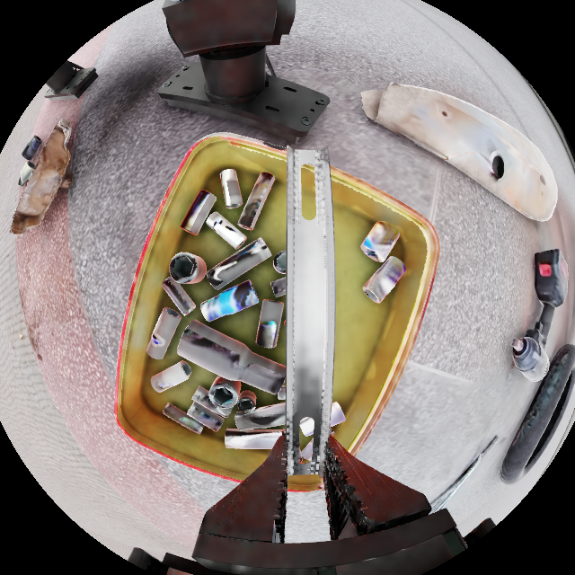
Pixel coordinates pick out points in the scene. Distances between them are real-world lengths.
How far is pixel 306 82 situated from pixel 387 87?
10.5 centimetres

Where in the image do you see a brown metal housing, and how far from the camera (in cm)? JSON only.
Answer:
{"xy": [66, 181], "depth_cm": 15.4}

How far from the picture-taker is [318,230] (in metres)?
0.099

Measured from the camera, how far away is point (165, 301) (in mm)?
186

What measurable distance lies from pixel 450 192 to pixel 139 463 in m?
0.573

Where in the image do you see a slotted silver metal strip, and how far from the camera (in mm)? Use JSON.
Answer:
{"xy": [312, 247], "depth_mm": 98}

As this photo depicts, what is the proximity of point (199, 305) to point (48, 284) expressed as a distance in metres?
0.247

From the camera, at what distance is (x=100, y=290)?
182 mm

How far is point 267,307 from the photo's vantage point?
178mm

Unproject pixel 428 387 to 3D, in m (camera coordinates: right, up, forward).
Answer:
(0.180, -0.128, 0.219)

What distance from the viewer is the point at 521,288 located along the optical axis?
0.240 metres

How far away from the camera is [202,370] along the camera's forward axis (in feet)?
0.626

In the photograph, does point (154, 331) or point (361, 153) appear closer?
point (154, 331)

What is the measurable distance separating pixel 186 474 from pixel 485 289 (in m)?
0.493

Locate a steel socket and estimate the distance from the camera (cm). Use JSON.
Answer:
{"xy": [272, 321], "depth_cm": 17.8}

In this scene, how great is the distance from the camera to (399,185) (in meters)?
0.210

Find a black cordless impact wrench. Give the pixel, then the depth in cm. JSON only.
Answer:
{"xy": [525, 347], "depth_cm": 19.6}

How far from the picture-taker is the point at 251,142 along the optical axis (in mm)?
140

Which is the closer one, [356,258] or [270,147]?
[270,147]

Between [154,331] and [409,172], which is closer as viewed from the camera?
[154,331]

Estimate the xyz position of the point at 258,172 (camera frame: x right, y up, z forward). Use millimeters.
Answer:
(-28, 110, 187)

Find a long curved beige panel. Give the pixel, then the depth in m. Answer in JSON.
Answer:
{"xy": [431, 122], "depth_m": 0.175}
